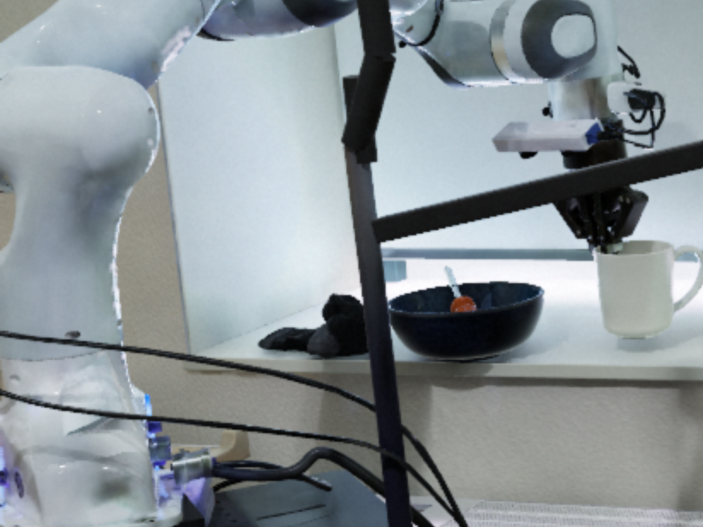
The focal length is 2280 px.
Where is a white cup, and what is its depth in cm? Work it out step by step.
Pixel: (644, 292)
Edge pixels: (597, 289), (701, 289)
Apparent size = 701 - 597 = 104 px
Physical size ≈ 12.3 cm
Depth = focal length × physical size / apparent size = 2280 × 12.3 / 104 = 269.7 cm
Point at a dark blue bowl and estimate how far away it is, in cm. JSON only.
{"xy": [476, 331], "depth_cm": 254.5}
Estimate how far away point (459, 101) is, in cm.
299.0
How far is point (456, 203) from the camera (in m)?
1.831
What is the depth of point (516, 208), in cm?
180.9
